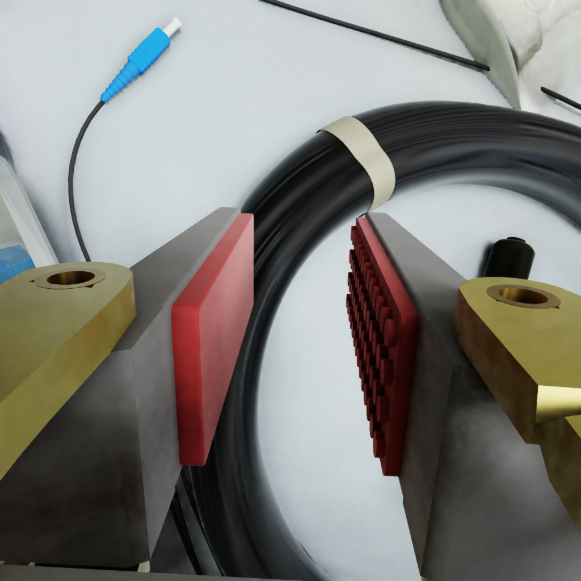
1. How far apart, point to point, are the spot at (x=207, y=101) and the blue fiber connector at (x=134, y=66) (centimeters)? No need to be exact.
~4 centimeters
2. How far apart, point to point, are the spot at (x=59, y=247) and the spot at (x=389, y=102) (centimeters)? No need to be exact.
~20 centimeters
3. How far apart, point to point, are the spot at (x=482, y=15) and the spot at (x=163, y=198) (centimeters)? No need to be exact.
~20 centimeters
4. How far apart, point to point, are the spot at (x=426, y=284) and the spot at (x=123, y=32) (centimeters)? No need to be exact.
~26 centimeters
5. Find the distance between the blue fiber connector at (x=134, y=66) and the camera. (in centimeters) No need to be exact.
~25 centimeters
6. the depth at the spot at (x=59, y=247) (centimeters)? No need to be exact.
~25 centimeters
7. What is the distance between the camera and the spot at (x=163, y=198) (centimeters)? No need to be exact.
~26 centimeters
